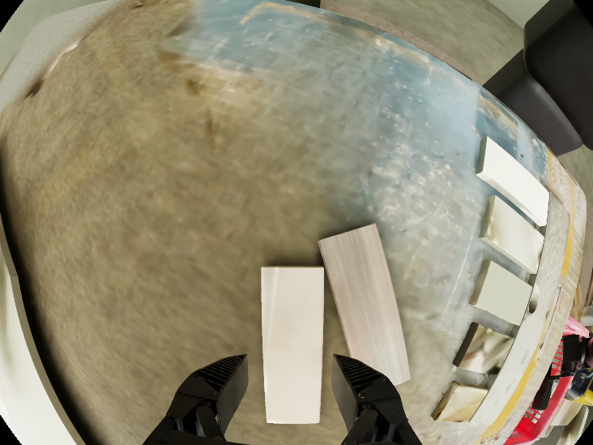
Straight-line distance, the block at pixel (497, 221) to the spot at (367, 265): 148 mm.
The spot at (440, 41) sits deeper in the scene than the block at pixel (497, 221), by 931 mm.
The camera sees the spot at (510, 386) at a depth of 164 mm.
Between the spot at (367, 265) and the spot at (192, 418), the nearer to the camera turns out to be the spot at (192, 418).
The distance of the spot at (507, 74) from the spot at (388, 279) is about 438 mm.
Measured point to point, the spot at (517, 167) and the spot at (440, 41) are 1638 mm apart.
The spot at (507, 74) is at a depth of 258 mm.
